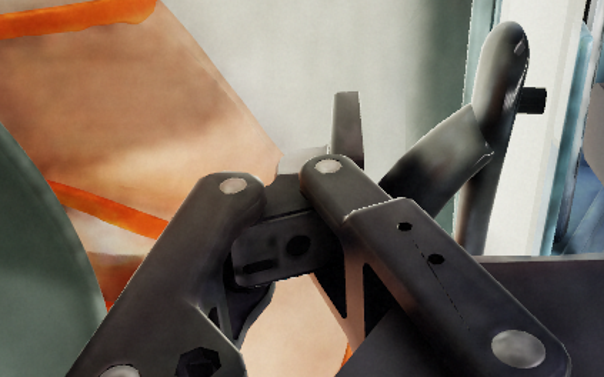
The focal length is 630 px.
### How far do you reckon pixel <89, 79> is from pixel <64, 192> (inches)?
Roughly 1.0 in.

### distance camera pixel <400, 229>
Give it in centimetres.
Roughly 9.7 cm.

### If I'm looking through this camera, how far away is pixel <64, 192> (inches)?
Roughly 5.4 in.

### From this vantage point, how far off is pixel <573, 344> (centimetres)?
Roughly 8.4 cm.

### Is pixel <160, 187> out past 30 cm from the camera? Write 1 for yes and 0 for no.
0

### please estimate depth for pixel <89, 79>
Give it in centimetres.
Roughly 13.8 cm.

